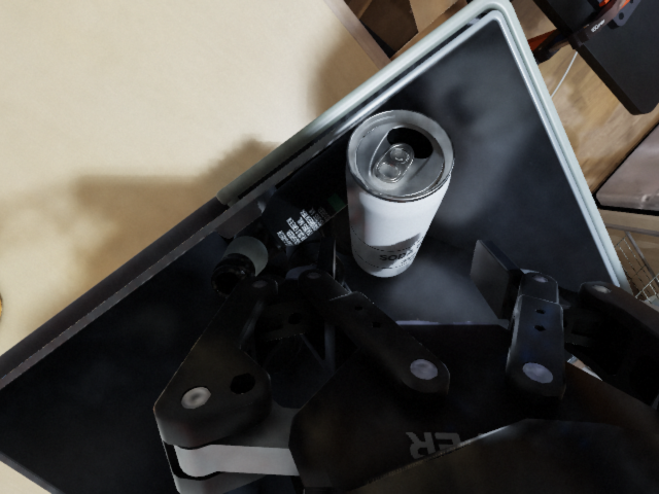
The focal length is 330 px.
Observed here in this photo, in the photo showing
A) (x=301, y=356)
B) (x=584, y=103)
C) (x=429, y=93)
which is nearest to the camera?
(x=429, y=93)

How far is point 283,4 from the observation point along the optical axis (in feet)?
1.326

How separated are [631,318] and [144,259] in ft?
0.504

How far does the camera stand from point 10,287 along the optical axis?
16.82 inches

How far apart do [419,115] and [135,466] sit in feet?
0.675

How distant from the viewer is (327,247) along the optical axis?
0.148 m

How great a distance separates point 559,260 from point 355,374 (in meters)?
0.132

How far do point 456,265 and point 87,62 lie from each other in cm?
45.2

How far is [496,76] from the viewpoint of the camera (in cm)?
11.7

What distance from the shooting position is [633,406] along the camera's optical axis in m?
0.070

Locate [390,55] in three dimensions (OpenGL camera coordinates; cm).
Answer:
(20.8, 63.8, -109.0)

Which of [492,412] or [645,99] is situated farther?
[645,99]

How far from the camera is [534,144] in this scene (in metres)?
0.122

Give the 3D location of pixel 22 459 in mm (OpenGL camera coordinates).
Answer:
(-97, -68, -111)

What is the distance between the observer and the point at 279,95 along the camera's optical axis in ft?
1.397

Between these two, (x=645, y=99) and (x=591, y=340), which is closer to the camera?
(x=591, y=340)

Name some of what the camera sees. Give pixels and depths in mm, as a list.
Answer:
- white can (390, 228): 184 mm

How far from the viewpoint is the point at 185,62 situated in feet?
1.319
